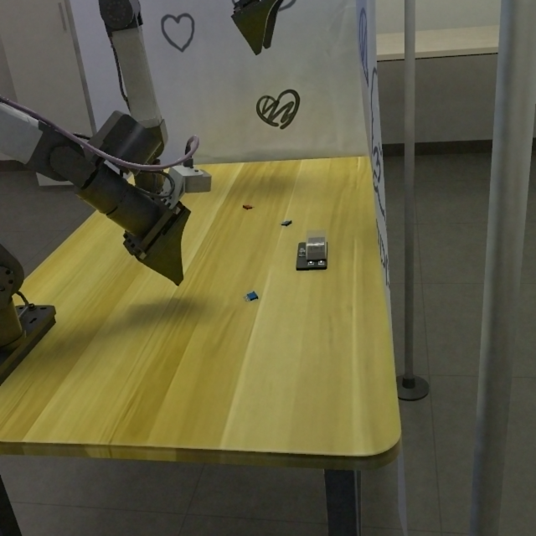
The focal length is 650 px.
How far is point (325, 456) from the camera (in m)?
0.665
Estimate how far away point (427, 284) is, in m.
2.510
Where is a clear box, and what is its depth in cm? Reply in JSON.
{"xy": [317, 239], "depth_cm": 106.0}
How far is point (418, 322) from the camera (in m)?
2.271
